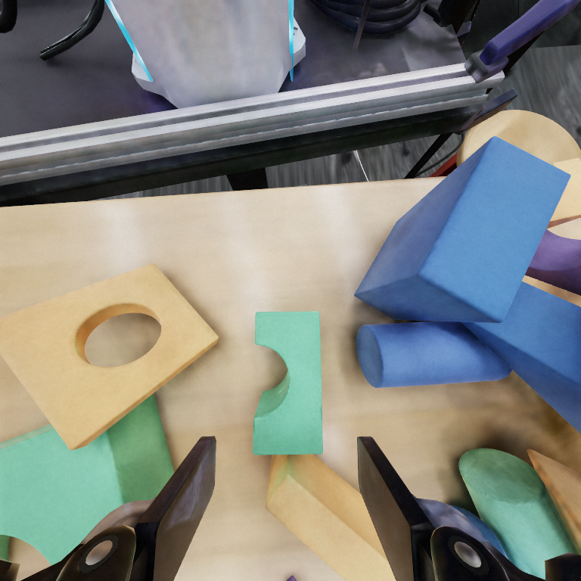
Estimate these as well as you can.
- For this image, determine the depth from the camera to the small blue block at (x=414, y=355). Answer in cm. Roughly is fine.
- 11 cm.
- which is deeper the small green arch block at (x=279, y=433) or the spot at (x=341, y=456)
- The spot at (x=341, y=456).
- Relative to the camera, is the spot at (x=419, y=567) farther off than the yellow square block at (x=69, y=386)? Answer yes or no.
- No.
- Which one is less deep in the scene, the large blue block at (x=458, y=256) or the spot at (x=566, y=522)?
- The large blue block at (x=458, y=256).
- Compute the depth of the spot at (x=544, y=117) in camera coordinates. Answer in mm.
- 537 mm.
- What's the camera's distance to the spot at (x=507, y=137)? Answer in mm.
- 528 mm.
